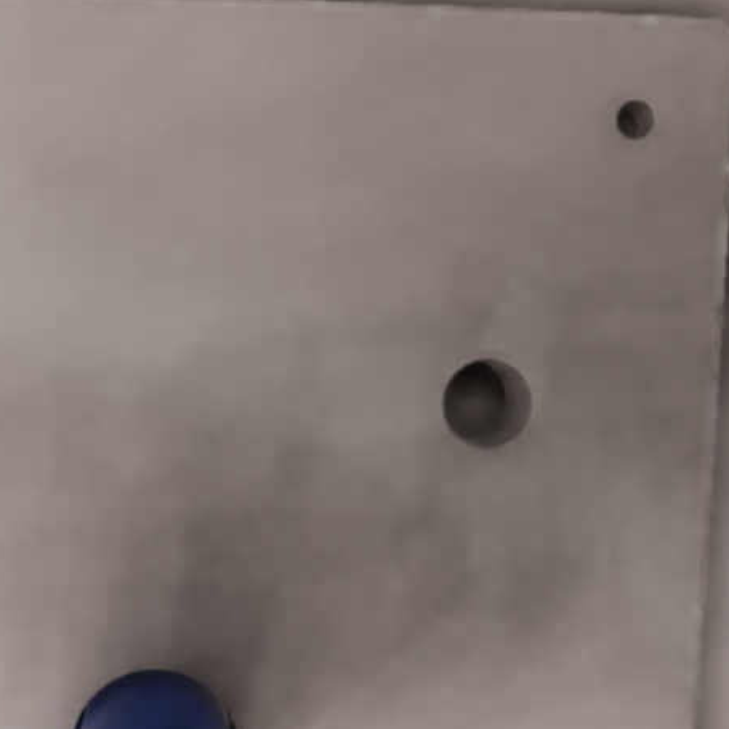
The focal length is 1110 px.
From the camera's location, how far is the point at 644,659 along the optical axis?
0.12 m

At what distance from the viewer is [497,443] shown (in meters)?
0.12

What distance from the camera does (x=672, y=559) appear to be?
12.0cm

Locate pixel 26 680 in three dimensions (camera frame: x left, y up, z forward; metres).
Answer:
(0.035, -0.033, 0.110)

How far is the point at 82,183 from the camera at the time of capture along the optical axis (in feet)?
0.36

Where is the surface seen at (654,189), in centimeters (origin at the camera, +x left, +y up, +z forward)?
(-2.9, 1.7, 11.9)

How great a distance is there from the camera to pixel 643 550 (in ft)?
0.39

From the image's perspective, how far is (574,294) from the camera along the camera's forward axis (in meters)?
0.12

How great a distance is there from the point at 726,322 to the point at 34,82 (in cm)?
7.8

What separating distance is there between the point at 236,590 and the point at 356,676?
0.050 ft

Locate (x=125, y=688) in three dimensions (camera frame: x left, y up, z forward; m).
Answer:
(0.024, -0.033, 0.110)

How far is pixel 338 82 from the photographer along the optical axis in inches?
4.46

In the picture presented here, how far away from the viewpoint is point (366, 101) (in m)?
0.11

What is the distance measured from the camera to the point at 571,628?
119mm
